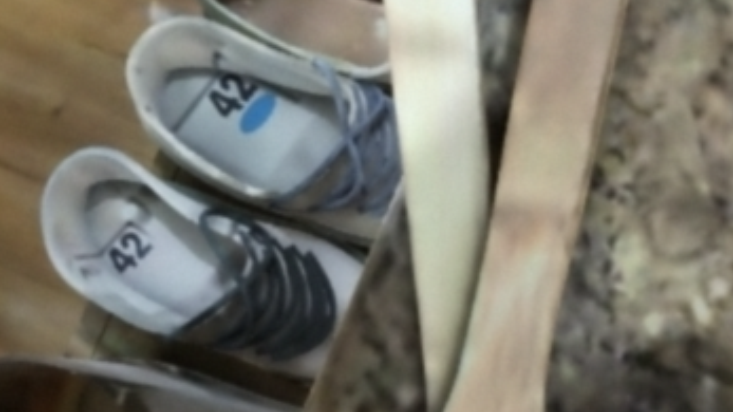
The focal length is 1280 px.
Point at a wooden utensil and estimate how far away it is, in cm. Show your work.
Location: (425, 7)
Edges: (393, 95), (483, 86)
Size in pixels = sqrt((483 - 393)**2 + (95 - 86)**2) = 90 px
Actual size ~ 2.3 cm
Depth = focal length * actual size / size in pixels = 1280 * 2.3 / 90 = 32.7 cm
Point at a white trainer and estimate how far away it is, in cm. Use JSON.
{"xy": [123, 214], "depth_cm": 73.9}
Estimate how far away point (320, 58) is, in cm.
71.4
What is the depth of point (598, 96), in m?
0.32
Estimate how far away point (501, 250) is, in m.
0.31
